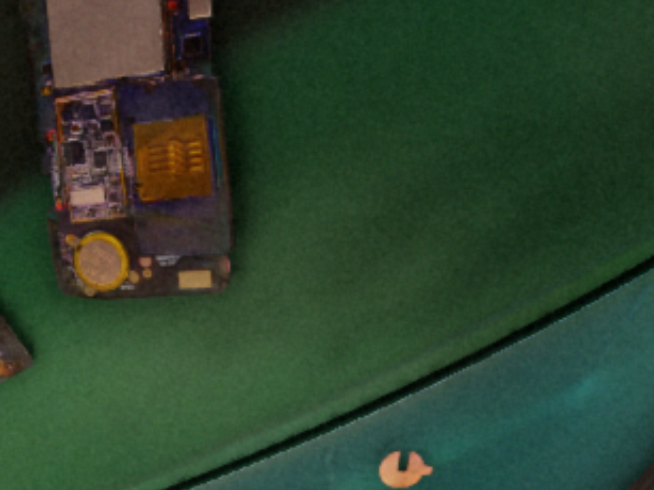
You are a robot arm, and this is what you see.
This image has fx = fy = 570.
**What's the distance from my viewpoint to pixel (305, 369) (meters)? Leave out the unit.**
0.206

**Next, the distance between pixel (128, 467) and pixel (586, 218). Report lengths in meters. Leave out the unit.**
0.208

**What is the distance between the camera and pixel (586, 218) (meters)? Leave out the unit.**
0.192

